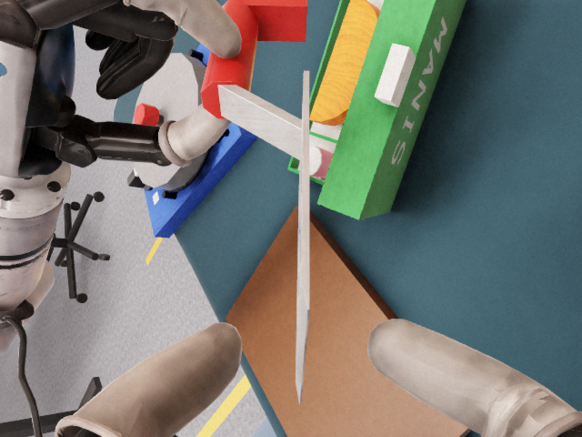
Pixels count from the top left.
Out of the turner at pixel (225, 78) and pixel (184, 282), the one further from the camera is pixel (184, 282).
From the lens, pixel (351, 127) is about 11.7 inches away.
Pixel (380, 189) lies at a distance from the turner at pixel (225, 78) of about 6.6 inches.
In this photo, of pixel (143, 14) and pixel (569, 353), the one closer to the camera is pixel (143, 14).
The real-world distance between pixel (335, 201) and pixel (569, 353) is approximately 6.5 inches.
